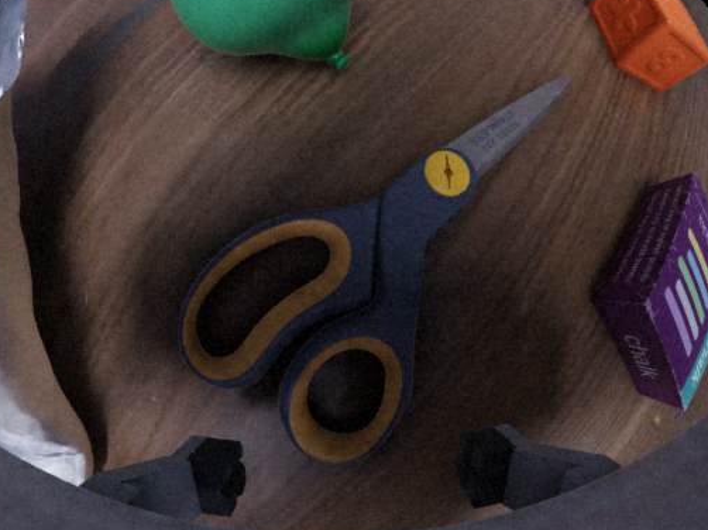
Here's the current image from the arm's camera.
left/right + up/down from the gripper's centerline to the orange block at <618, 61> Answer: 16.1 cm to the right / 17.7 cm up
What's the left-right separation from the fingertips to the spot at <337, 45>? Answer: 0.3 cm to the left
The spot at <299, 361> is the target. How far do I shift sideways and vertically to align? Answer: 1.6 cm to the left / 2.7 cm up
